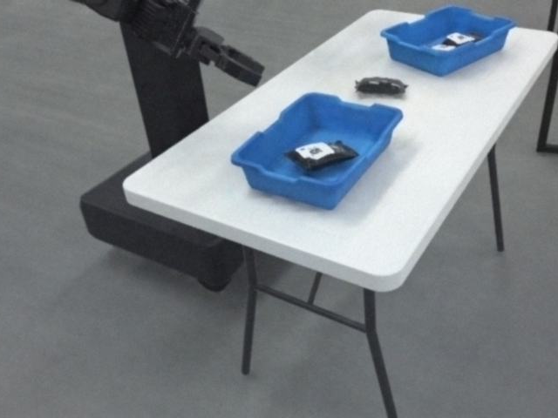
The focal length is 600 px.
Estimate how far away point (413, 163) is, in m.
1.22
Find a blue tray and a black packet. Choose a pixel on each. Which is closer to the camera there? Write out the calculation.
Blue tray: pixel (412, 50), depth ~ 156.5 cm
Black packet: pixel (327, 157), depth ~ 118.3 cm
Comparison: 118.3 < 156.5
Closer: black packet
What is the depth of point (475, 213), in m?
2.31
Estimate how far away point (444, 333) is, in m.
1.83
